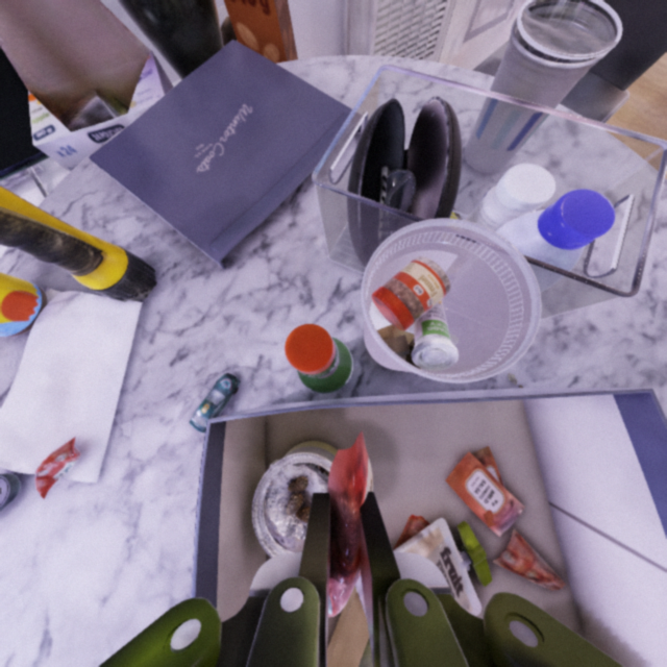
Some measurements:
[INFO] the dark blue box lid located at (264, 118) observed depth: 0.342 m
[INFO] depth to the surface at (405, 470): 0.244 m
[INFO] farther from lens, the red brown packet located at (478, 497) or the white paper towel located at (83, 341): the white paper towel
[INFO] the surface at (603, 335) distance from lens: 0.270 m
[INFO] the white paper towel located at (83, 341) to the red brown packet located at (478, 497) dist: 0.514 m
